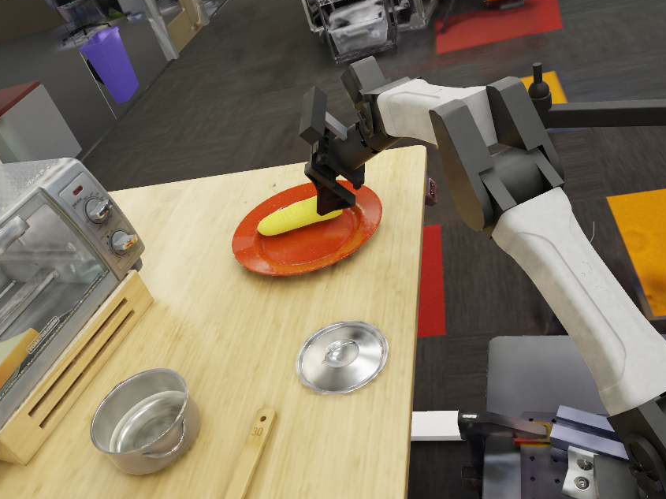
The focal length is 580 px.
From the look of it, the wooden slotted spatula at (236, 487) is 24 inches from the camera.
Straight-line distance, the wooden slotted spatula at (236, 487) to the silver pot lid at (344, 351): 8 inches.
Between the silver pot lid at (344, 351) and point (332, 243), the one more in the foreground is the silver pot lid at (344, 351).
The wooden slotted stand at (130, 290) and point (332, 396) sit about 15 inches from each other.
Measured from the camera, the wooden slotted stand at (130, 290) is 35 inches away.
Seen from the camera, point (106, 238) lies at a depth of 34 inches.
From the lens, point (332, 396) is about 27 inches away.
